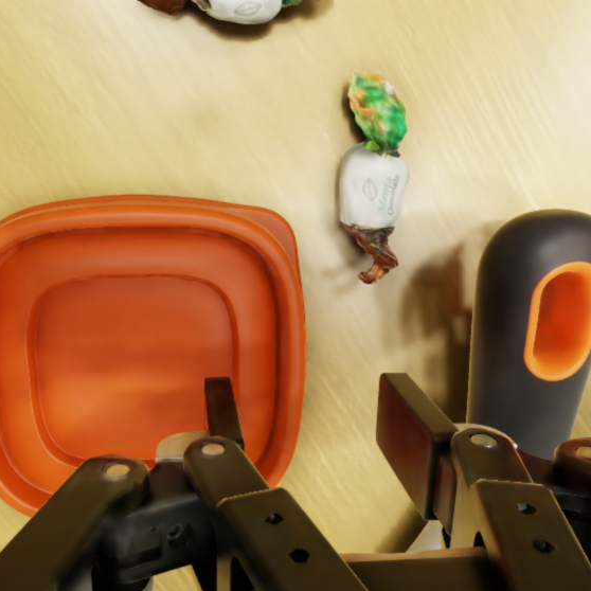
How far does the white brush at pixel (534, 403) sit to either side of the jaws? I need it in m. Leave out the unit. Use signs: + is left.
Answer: -0.072
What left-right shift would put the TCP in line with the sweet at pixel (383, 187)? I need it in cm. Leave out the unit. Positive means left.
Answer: -2.8
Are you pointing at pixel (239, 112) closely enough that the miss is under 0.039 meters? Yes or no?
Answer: No.
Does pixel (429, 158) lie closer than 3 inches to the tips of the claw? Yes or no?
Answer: No.
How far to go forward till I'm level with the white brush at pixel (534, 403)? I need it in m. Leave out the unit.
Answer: 0.009
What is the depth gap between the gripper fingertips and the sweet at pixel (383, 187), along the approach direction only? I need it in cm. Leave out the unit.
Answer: 3.0
